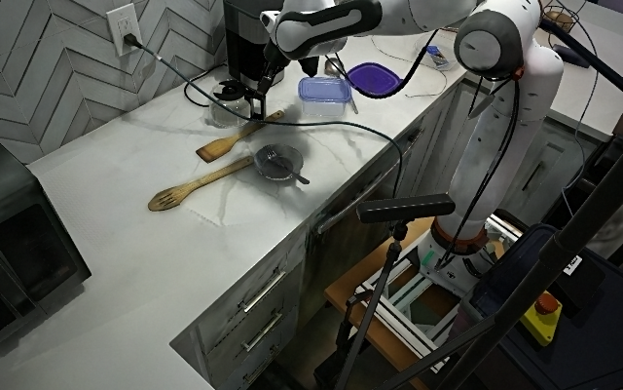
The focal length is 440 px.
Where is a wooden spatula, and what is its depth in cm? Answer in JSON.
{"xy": [208, 156], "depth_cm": 120.7}
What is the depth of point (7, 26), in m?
0.93
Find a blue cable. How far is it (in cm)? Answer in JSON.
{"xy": [146, 70], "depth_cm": 120.6}
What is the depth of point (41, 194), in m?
0.72
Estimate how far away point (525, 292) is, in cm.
66.2
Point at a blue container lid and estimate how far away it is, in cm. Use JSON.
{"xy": [331, 87], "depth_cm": 135.2}
